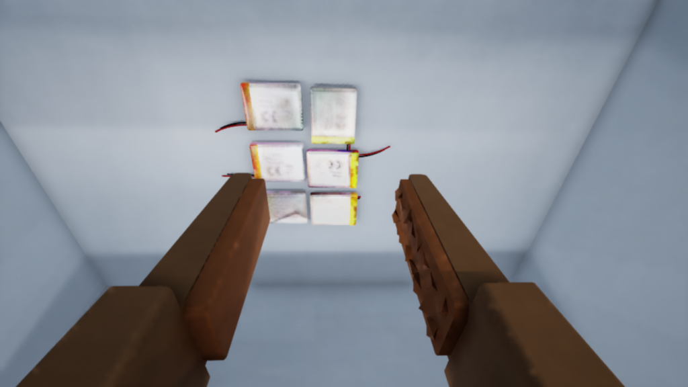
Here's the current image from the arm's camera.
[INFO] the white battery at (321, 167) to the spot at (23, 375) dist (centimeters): 18.8
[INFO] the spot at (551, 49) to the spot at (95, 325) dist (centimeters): 17.1
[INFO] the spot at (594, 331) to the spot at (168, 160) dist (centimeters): 23.8
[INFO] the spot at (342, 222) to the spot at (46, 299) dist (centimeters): 17.1
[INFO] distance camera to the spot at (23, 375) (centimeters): 14.5
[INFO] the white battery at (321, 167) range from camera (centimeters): 14.8
